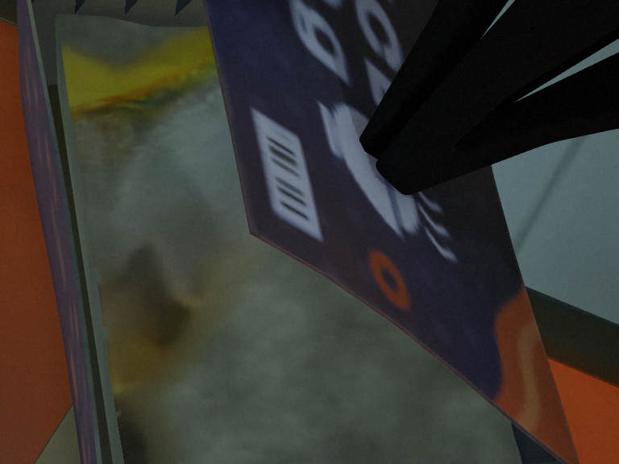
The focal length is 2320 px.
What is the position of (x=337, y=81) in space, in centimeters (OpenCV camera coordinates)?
(0.6, -3.2, 49.0)

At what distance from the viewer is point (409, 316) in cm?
45.7

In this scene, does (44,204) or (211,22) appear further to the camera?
(44,204)

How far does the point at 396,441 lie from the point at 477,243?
2.02 inches

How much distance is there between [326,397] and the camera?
0.540 meters

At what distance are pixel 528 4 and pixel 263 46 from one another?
2.11 inches

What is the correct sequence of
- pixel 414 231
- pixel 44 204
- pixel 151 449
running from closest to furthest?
1. pixel 414 231
2. pixel 151 449
3. pixel 44 204

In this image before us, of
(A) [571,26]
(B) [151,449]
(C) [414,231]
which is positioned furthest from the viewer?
(B) [151,449]

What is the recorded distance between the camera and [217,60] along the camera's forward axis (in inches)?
17.53

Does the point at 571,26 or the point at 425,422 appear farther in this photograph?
the point at 425,422

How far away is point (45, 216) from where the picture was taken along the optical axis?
0.586m

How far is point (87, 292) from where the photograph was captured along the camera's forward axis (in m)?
0.588

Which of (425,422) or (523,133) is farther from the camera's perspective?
(425,422)

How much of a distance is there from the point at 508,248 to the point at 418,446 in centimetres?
5.0

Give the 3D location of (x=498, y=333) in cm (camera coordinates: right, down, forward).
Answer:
(4.1, 2.2, 49.9)

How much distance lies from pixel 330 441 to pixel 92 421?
0.205 ft

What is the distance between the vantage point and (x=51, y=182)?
22.02 inches

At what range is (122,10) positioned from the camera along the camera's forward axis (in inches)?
23.83

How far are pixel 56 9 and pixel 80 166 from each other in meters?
0.053

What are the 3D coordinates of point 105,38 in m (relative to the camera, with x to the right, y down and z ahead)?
(-0.053, -0.050, 0.603)

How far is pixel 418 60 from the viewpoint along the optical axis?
473 millimetres

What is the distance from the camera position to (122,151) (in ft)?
1.892

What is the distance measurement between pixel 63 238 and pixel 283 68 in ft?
0.322
